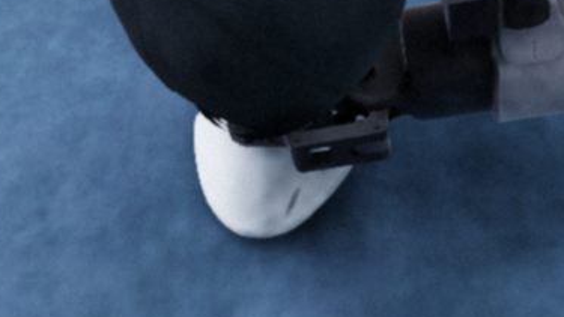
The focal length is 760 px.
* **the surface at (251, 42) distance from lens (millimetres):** 375
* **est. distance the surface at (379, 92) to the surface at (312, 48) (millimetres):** 114
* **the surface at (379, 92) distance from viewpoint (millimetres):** 486
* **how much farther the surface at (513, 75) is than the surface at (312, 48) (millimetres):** 84
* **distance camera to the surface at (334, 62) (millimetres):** 395
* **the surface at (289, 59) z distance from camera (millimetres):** 384
